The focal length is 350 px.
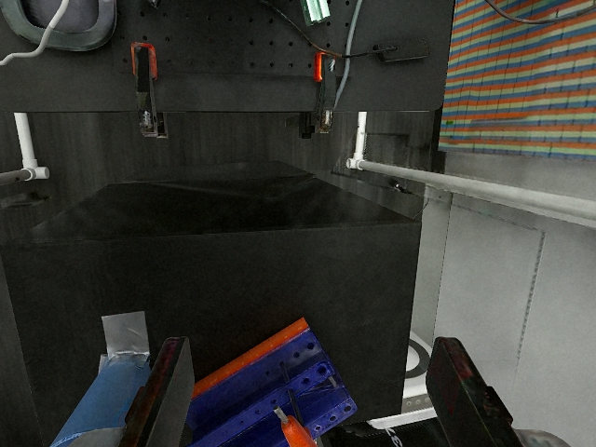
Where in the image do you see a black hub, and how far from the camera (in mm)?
(402, 46), 477 mm

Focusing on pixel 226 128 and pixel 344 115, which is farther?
pixel 344 115

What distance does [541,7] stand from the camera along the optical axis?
0.964 meters

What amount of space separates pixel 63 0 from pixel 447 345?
1.051ft

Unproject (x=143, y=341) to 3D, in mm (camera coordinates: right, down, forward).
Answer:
(-190, 145, 421)

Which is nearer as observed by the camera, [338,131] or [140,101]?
[140,101]

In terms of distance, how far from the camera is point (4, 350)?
1304 millimetres

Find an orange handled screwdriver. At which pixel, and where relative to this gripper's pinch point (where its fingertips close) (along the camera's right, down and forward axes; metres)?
(291, 429), offset (-0.009, 0.137, 0.178)

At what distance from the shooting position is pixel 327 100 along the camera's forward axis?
0.443 metres

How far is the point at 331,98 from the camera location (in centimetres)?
44.3

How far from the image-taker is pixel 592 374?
1045mm

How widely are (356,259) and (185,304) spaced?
0.743 feet

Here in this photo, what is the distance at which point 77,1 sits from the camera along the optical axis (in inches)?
15.23

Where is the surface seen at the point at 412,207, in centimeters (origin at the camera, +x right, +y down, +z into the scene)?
(51.7, -7.4, 158.4)

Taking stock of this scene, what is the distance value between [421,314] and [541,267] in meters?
0.670

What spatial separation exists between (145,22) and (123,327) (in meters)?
0.362

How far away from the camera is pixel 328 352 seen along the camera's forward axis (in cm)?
49.3

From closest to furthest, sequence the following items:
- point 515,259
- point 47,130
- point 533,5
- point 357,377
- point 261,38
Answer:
point 261,38 → point 357,377 → point 533,5 → point 47,130 → point 515,259

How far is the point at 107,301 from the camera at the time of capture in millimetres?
399
